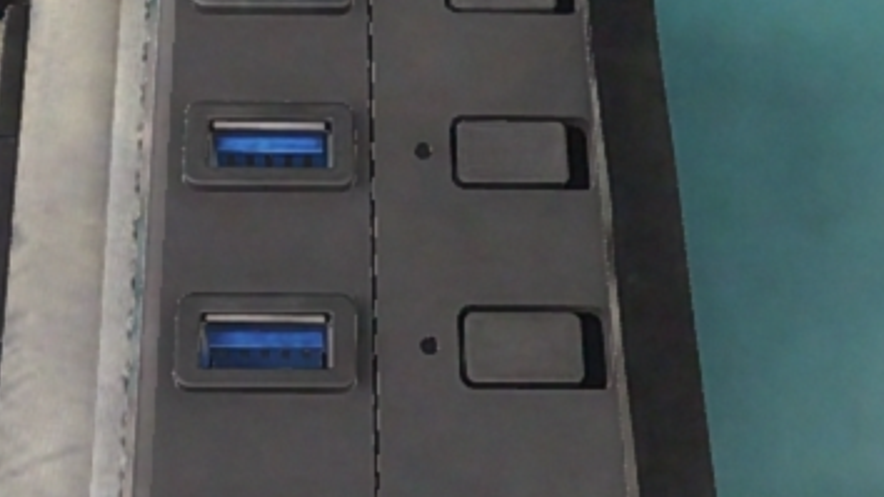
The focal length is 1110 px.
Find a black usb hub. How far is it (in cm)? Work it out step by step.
Pixel: (383, 41)
Edge pixels: (140, 322), (611, 322)
Span in the image = 611 - 140 = 471 px
True span ~ 4.6 cm
Distance = focal length * true span / span in the image = 1110 * 4.6 / 471 = 10.8 cm
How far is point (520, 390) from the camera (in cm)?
10.5
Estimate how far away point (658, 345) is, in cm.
15.4
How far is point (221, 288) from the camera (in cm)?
10.8
